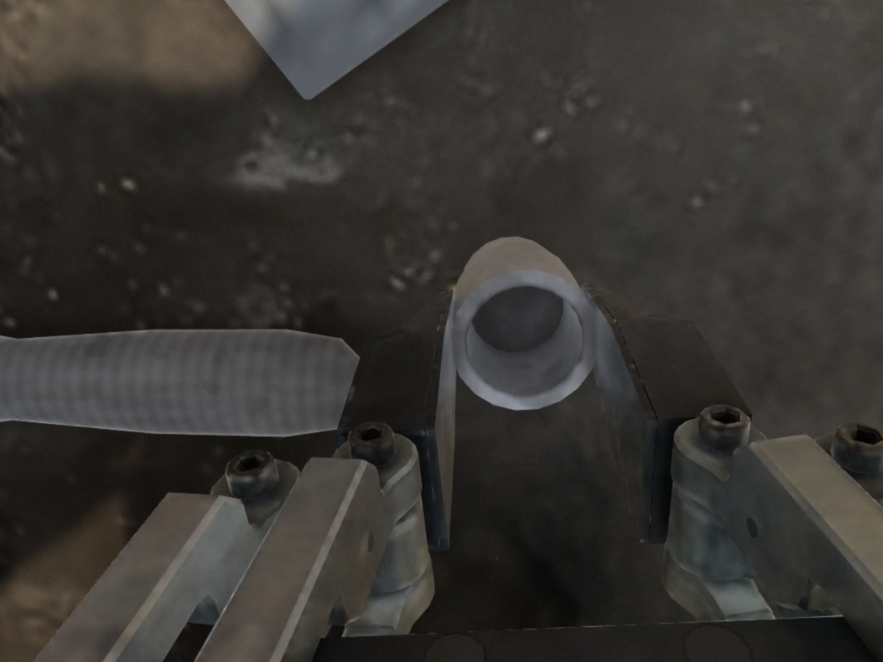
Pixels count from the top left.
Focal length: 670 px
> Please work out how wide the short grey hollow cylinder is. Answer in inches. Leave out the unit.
1.0
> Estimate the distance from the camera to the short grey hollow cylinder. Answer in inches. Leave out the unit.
5.7
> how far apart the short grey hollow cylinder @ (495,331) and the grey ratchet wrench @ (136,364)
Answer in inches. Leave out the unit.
4.4
